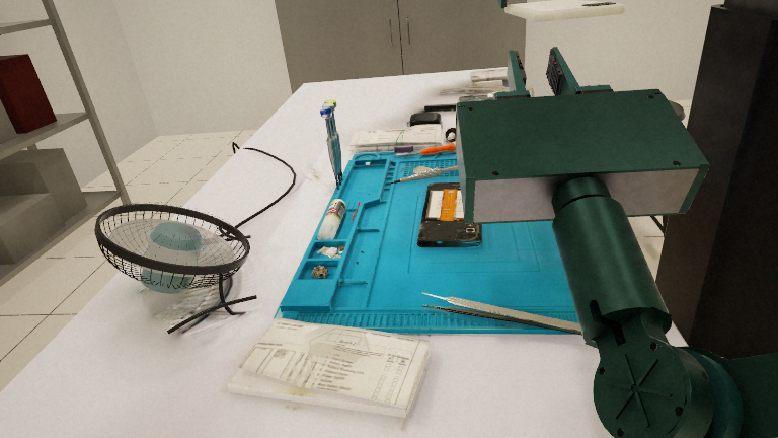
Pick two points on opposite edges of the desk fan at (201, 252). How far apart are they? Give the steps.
Actual size ≈ 12.8 cm
Endpoints: (126, 274), (247, 240)
Size in the image = √((247 − 126)² + (274 − 240)²) = 126 px
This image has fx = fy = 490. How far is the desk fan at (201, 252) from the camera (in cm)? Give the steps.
Depth = focal length × actual size ÷ size in the image = 490 × 12.8 ÷ 126 = 49.8 cm
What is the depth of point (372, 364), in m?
0.40
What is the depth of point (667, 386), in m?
0.22
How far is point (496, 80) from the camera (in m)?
1.18
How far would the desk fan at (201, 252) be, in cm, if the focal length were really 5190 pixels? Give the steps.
Depth = focal length × actual size ÷ size in the image = 5190 × 12.8 ÷ 126 = 527.2 cm
